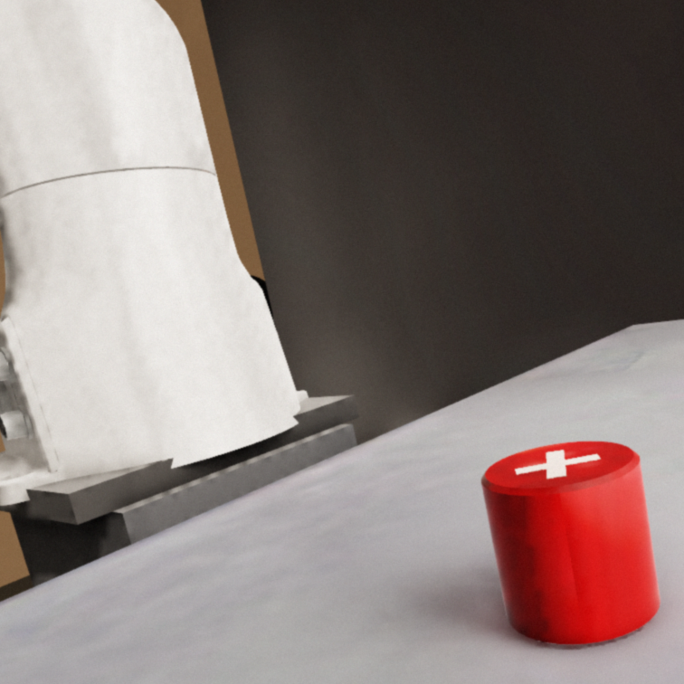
Q1. Please work out how wide the red cylinder is. Reply in plain English.
A1. The breadth of the red cylinder is about 0.029m.

